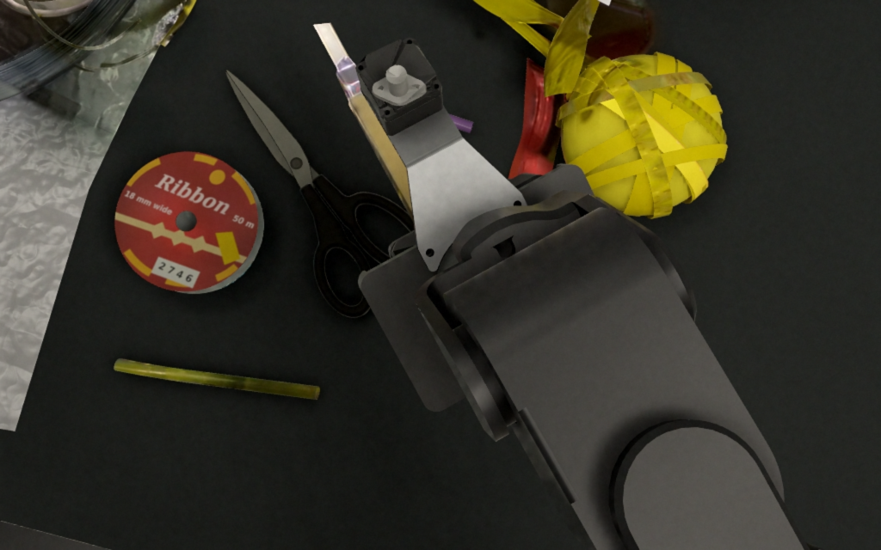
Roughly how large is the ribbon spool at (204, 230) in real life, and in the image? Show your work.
Actual size: about 8.1 cm
Edge pixels: (123, 190), (255, 256)
Size in the image = sqrt((255 - 123)^2 + (256 - 190)^2) = 148 px
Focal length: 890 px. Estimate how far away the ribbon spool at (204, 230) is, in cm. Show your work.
Depth = focal length * actual size / size in the image = 890 * 8.1 / 148 = 48.7 cm
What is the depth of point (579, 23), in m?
0.501
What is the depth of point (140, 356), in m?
0.515
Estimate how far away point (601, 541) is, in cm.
24.7
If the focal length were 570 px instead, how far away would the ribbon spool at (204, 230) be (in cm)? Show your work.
Depth = focal length * actual size / size in the image = 570 * 8.1 / 148 = 31.2 cm
